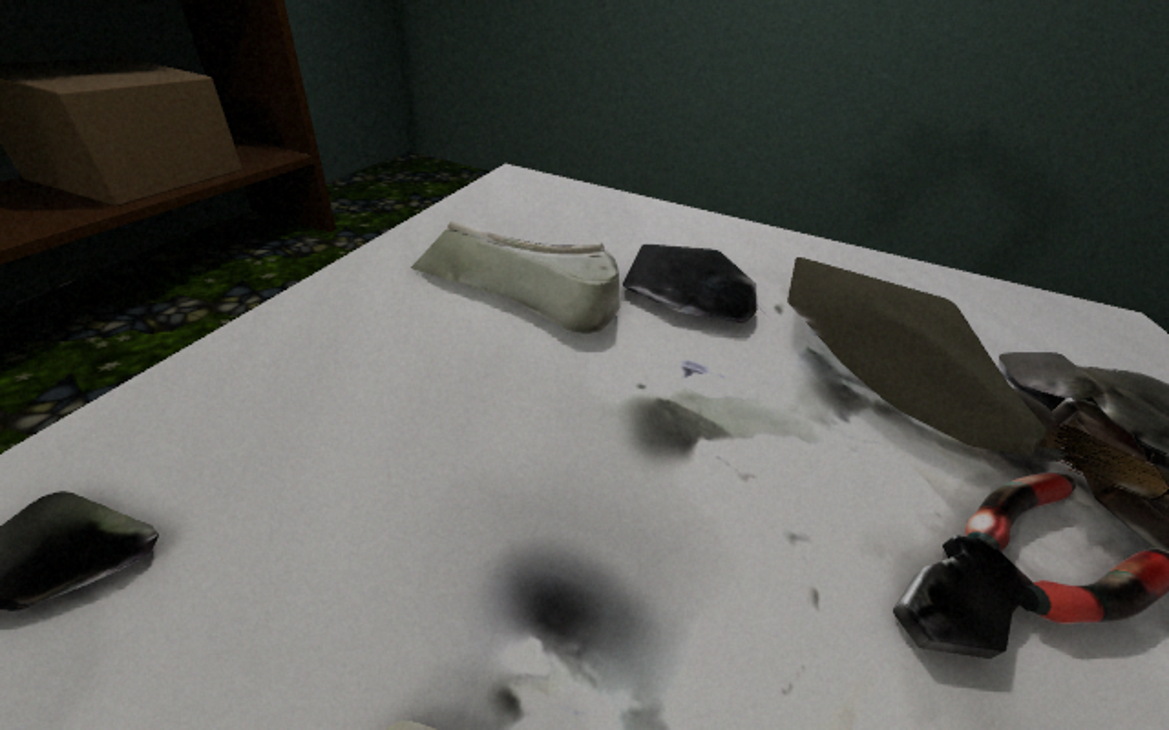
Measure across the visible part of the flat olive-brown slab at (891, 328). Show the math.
True size ≈ 20.7 cm
Endpoints: (813, 261), (1035, 451)
Apparent size = sqrt((1035 - 813)^2 + (451 - 261)^2) = 292 px
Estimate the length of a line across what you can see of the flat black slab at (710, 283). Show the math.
True size ≈ 11.0 cm
Endpoints: (630, 269), (756, 291)
Apparent size = sqrt((756 - 630)^2 + (291 - 269)^2) = 128 px
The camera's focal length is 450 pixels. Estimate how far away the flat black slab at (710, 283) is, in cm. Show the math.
Depth = focal length * true size / apparent size = 450 * 11.0 / 128 = 38.7 cm
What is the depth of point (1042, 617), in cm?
20.1
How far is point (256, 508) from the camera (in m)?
0.191
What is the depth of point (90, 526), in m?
0.169
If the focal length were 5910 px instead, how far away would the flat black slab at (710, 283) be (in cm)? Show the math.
Depth = focal length * true size / apparent size = 5910 * 11.0 / 128 = 507.9 cm
